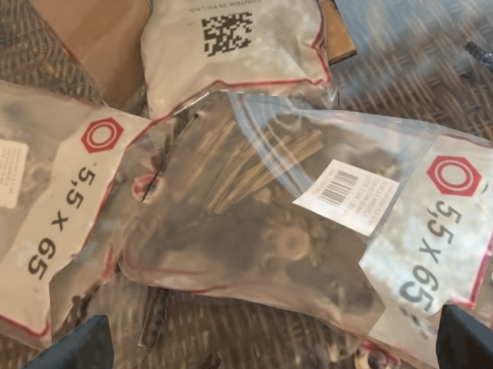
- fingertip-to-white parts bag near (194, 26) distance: 26.0 cm
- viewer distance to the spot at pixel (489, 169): 26.6 cm
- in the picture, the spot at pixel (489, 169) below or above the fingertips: above
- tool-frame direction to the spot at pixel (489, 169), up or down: down
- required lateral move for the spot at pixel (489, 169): right
